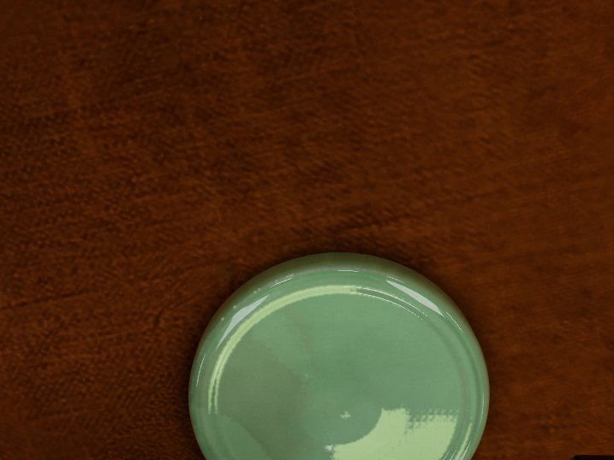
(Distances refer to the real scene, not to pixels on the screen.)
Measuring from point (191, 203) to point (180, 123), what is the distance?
21 millimetres

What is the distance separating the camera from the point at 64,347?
21.1 cm

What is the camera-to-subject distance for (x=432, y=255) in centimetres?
20.2

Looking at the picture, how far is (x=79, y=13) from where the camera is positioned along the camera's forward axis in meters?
0.186

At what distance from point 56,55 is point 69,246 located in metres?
0.051

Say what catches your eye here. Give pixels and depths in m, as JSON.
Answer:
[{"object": "green jar lid", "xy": [330, 401], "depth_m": 0.204}]

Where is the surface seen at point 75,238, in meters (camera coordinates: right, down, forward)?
(-0.064, 0.002, 0.202)

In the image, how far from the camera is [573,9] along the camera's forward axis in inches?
7.31

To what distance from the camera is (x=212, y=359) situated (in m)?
0.199

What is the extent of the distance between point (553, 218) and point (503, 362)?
0.044 metres

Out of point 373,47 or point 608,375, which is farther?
point 608,375

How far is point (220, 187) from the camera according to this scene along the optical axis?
19.7 cm

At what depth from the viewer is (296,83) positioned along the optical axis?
19.0 cm

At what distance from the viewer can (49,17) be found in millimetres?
187

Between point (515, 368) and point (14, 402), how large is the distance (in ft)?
0.485

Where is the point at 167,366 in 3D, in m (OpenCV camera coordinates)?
(-0.041, 0.040, 0.212)

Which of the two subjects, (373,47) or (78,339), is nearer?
(373,47)

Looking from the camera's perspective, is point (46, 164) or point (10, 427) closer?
point (46, 164)
